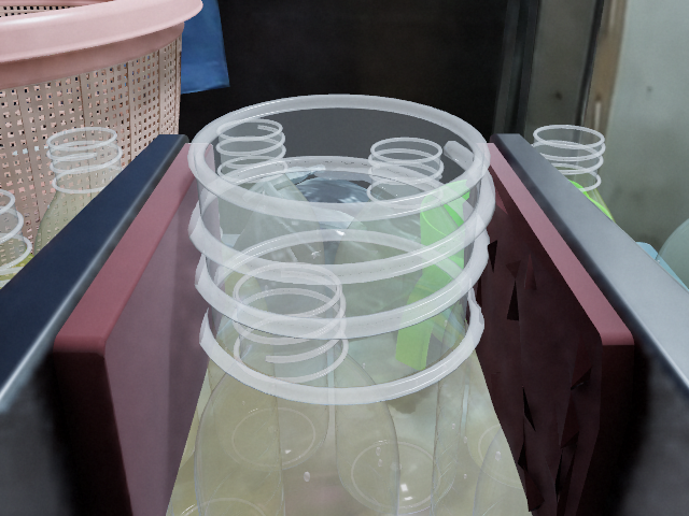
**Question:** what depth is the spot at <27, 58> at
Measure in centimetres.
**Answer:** About 36.1 cm.

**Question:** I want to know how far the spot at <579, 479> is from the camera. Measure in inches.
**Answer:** The spot at <579, 479> sits about 1.8 in away.

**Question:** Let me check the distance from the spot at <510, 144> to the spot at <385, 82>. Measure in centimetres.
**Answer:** Roughly 74.8 cm in a straight line.

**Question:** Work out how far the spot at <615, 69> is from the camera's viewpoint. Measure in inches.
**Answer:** About 26.0 in from the camera.

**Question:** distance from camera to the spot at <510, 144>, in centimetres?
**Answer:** 7.6 cm or so.

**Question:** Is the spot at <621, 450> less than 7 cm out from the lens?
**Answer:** Yes

